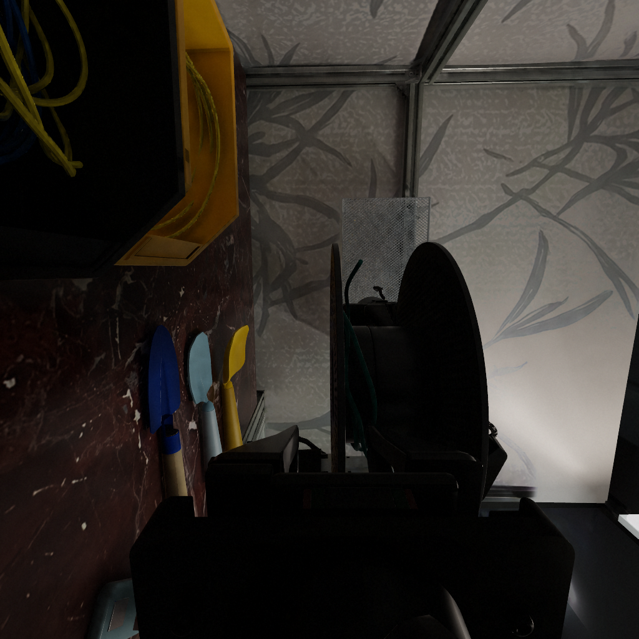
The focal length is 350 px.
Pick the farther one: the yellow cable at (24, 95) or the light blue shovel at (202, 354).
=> It's the light blue shovel.
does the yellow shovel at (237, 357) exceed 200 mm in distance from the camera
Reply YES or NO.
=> YES
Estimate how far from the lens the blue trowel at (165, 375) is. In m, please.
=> I'd say 0.325 m.
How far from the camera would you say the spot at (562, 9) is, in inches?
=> Roughly 22.9 in.
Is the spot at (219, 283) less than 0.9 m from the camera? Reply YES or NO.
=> YES
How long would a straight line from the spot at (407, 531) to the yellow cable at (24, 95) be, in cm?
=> approx 16.2 cm
